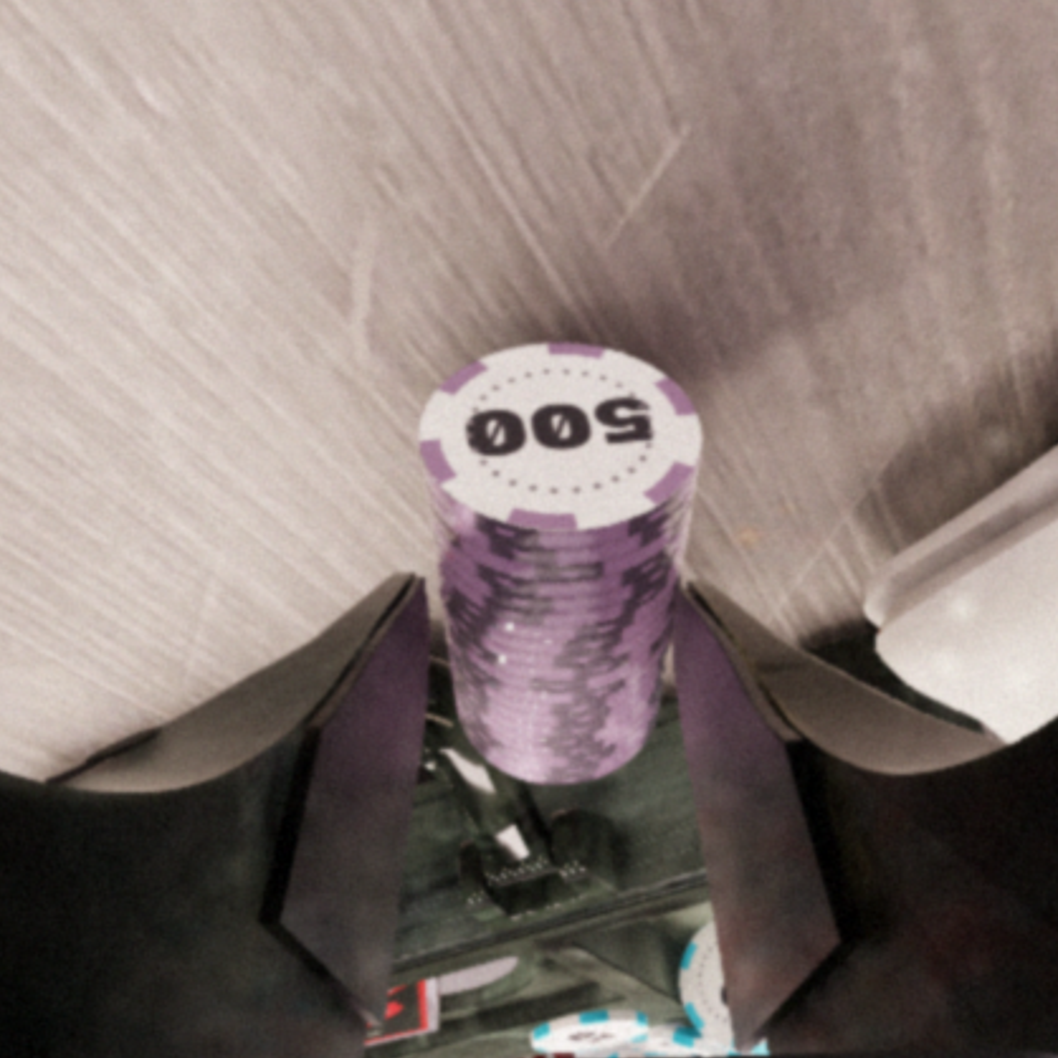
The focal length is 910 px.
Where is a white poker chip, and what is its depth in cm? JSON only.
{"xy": [563, 1041], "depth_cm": 30.0}
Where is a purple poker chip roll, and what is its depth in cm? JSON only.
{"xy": [573, 545], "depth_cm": 11.4}
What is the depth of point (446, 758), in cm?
20.5
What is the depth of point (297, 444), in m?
0.17
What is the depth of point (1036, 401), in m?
0.18
